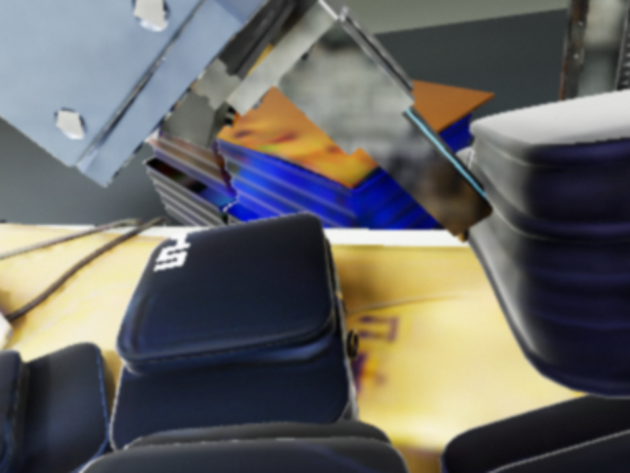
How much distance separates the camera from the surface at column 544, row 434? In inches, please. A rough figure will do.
9 inches.
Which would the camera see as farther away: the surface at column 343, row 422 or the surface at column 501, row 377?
The surface at column 501, row 377.
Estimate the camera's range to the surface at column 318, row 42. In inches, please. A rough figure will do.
5 inches.
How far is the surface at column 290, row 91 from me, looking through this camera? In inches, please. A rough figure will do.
6 inches.
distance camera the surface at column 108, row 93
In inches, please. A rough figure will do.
3 inches.
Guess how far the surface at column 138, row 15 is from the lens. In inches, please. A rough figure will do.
3 inches.
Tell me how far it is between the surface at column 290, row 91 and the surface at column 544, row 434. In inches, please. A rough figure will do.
7 inches.
